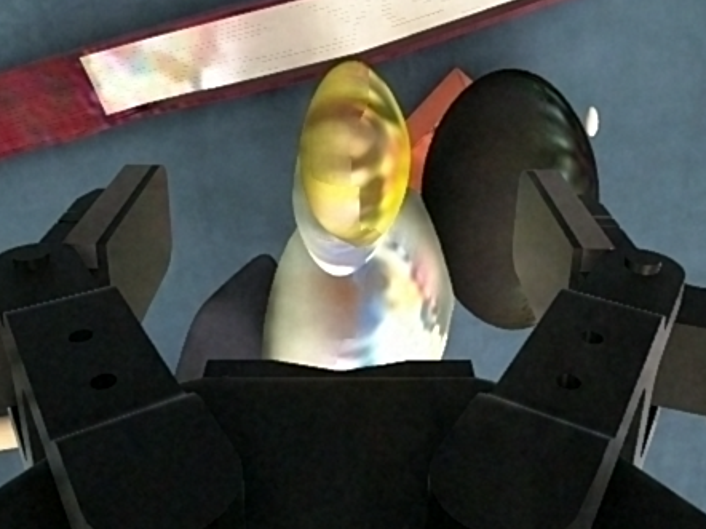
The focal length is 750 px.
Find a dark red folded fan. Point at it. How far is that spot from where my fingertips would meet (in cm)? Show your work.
Where the fingertips would meet: pixel (344, 210), depth: about 15.3 cm
Dark red folded fan: pixel (55, 106), depth: about 29.4 cm
Forward = object depth - fingertip depth = 29.4 - 15.3 = 14.1 cm
Right of the fingertips: about -12.1 cm
Down from the fingertips: about -3.1 cm
Straight-line distance = sqrt(forward^2 + right^2 + down^2) = sqrt(14.1^2 + (-12.1)^2 + (-3.1)^2) = 18.8 cm
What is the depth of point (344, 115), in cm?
13.6
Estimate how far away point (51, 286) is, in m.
0.098
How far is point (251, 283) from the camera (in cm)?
19.8
